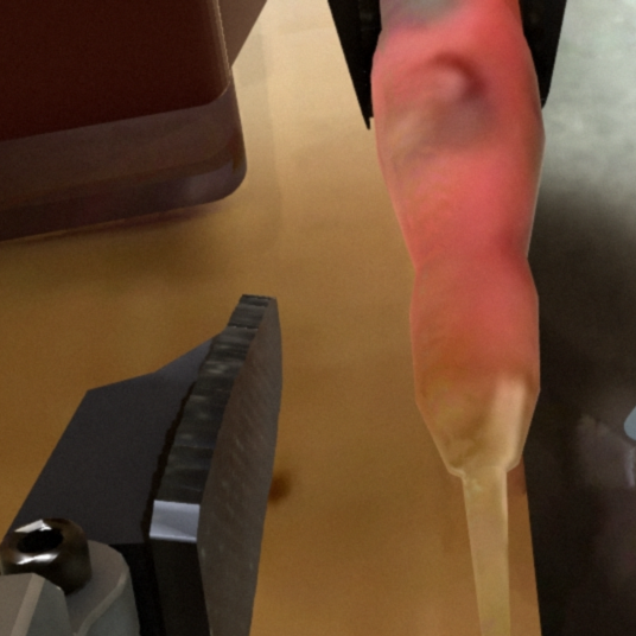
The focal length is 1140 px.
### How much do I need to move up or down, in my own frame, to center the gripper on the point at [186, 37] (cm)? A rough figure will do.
up: 1

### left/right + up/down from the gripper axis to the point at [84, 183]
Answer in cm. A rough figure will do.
left: 9 / down: 3

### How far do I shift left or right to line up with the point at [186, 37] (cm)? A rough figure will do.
left: 6

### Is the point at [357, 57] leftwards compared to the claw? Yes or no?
Yes.

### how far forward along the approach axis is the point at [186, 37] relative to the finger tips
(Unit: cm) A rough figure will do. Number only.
17

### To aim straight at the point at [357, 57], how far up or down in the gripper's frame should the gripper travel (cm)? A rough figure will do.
up: 3

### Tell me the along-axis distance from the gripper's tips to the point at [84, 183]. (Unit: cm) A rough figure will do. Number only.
18

